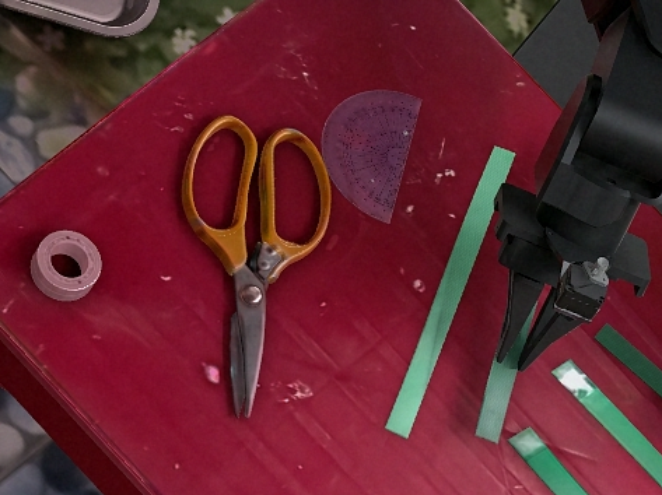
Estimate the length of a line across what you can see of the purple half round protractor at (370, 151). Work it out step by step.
Real span ≈ 5.8 cm
Endpoints: (322, 139), (405, 160)
Apparent span = √((405 - 322)² + (160 - 139)²) = 86 px
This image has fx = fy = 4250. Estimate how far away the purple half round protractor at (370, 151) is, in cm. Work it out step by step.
Depth = focal length × real span / apparent span = 4250 × 5.8 / 86 = 286.6 cm
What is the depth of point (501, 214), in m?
2.657
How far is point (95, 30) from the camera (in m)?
3.296
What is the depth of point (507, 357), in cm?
272.6
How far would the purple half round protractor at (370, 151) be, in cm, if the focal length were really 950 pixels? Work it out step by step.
Depth = focal length × real span / apparent span = 950 × 5.8 / 86 = 64.1 cm
